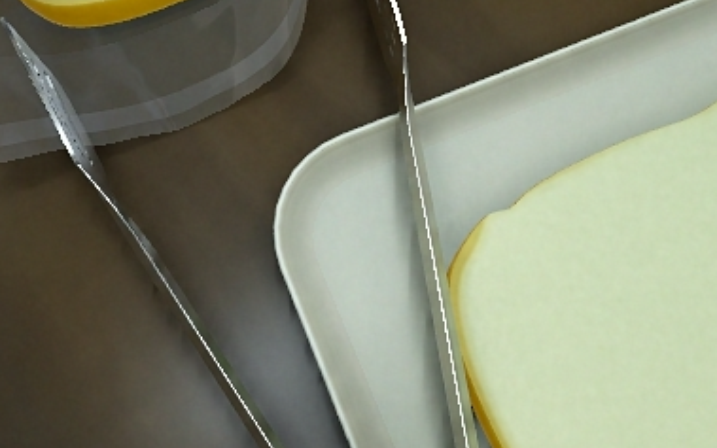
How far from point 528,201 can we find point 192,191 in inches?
4.20

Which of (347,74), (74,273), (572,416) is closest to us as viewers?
(572,416)

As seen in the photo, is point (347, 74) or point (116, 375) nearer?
point (116, 375)

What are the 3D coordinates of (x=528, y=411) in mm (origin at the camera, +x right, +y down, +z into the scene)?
(44, 49, 180)

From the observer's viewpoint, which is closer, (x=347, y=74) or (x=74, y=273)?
(x=74, y=273)

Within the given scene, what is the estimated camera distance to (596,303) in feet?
0.618

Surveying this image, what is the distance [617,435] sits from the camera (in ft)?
0.584

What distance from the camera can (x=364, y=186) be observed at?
0.213m

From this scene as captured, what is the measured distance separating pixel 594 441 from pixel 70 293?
6.22 inches

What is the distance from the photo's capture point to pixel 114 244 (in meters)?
0.209

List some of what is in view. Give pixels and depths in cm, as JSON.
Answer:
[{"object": "clear plastic film", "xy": [250, 68], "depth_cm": 22.1}]

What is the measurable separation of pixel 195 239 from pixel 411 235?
6.9cm

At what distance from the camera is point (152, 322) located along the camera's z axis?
20.2 cm

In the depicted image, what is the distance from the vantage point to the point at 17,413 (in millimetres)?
193

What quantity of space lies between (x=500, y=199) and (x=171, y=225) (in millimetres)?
106

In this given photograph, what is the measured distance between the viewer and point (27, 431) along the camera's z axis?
7.54 inches

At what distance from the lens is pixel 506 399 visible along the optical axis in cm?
18.0

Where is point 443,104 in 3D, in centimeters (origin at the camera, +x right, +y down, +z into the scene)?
(2.7, -3.9, 21.4)
